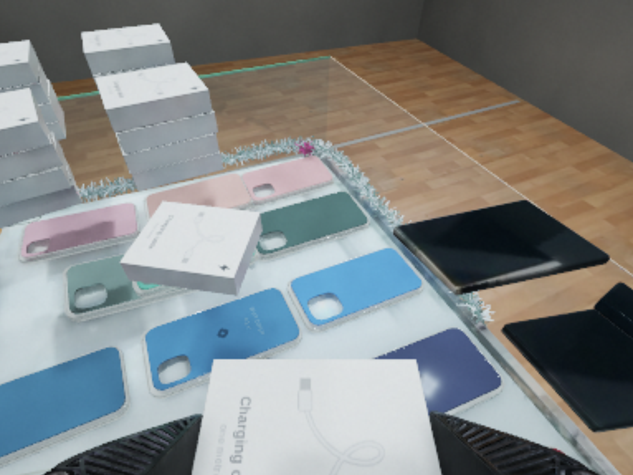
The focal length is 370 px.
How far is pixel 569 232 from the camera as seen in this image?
27.5cm

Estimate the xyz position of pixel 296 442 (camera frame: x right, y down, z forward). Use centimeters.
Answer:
(-0.7, 6.9, 12.1)

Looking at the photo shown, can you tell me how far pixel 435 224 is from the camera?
0.278m

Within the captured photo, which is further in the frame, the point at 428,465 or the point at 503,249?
the point at 503,249

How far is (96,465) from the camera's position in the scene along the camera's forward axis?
0.090 metres

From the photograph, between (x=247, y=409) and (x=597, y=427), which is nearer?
(x=247, y=409)

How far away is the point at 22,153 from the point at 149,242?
0.121 m

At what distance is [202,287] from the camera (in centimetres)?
25.1

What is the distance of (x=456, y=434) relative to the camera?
10.9 centimetres

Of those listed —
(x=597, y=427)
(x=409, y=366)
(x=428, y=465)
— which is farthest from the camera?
(x=597, y=427)

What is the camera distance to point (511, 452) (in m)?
0.098

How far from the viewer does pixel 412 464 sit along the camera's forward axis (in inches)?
4.62

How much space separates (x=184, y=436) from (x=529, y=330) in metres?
0.192

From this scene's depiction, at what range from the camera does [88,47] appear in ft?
1.208

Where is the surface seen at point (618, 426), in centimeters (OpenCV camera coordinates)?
(14.3, 9.0, 17.6)

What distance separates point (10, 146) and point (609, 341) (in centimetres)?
40.7
